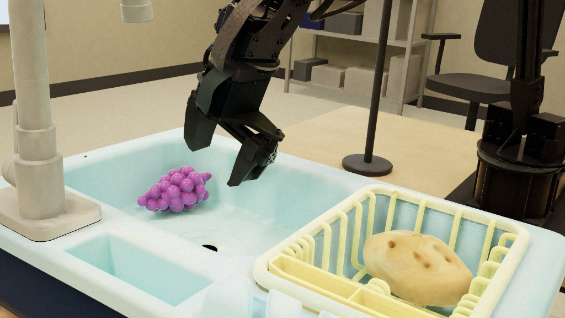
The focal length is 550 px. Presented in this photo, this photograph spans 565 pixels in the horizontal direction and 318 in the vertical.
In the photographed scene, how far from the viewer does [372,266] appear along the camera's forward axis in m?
0.40

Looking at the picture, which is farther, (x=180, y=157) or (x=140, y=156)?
(x=180, y=157)

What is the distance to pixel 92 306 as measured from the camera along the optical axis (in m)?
0.33

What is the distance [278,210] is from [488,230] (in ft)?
0.63

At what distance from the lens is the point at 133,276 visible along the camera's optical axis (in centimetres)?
35.7

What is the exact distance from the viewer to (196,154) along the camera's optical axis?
0.56m

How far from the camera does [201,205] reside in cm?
54.8

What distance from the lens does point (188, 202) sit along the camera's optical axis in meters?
0.52

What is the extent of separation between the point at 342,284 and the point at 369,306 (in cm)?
1.9

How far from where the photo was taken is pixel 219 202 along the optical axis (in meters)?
0.56

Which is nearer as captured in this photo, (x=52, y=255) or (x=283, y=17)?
(x=52, y=255)

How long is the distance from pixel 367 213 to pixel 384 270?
0.228ft

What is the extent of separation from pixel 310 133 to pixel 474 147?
28.9 centimetres

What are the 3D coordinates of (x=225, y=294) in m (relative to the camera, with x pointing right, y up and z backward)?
(-0.029, -0.068, -0.277)

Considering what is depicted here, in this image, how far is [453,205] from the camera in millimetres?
424

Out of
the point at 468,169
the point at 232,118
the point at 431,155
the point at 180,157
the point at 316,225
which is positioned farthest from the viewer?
the point at 431,155

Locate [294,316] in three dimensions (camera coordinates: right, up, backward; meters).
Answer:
(0.006, -0.074, -0.261)
